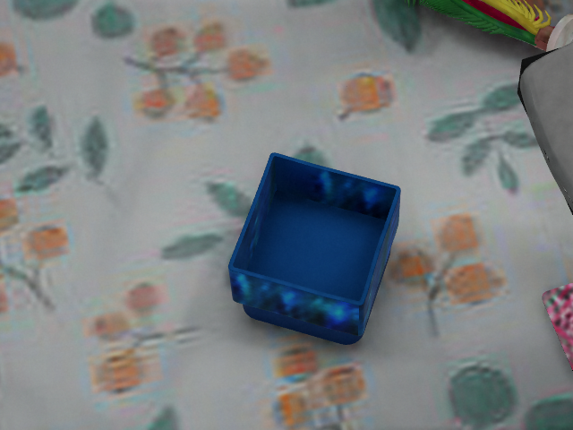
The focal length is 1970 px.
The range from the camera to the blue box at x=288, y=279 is 35.4 inches.
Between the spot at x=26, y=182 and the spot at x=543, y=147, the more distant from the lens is the spot at x=26, y=182.
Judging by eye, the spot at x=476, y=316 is 35.8 inches from the camera.
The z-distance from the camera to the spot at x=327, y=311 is 34.3 inches.
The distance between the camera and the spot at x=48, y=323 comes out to 36.0 inches.
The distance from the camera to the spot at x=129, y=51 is 38.5 inches.
